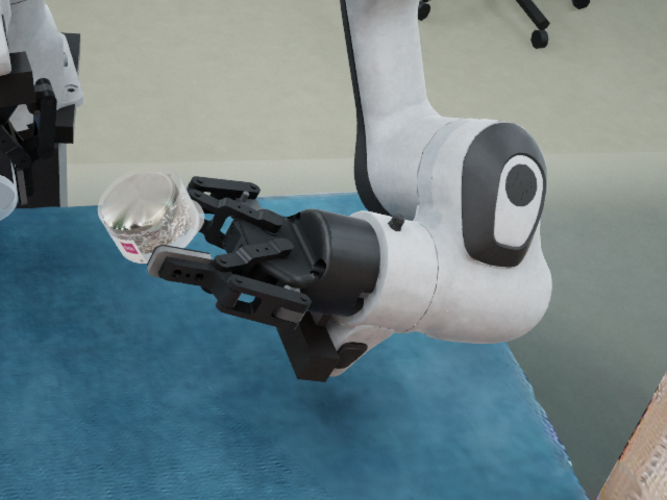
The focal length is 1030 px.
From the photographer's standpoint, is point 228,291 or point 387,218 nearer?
point 228,291

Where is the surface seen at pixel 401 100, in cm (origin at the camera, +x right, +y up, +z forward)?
(5.7, 12.6, 86.5)

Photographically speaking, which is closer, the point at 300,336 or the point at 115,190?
the point at 115,190

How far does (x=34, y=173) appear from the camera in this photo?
3.693 feet

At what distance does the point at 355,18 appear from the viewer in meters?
0.823

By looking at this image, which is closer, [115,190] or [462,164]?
[115,190]

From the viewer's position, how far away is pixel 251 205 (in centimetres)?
76.5

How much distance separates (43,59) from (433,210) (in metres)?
0.504

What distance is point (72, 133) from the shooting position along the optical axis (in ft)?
3.645

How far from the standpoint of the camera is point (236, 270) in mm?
682

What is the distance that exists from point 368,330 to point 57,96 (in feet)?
1.744

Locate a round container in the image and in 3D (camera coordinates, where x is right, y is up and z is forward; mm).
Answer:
[139,203], at (-125, 30, 662)

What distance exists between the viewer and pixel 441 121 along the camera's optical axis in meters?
0.831

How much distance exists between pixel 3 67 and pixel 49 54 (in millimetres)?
442

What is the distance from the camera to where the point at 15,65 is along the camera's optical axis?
683mm

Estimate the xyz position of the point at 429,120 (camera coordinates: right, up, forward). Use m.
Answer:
(0.079, 0.107, 0.845)

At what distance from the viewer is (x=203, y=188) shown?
73.9 centimetres

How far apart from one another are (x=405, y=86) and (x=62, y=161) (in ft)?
1.614
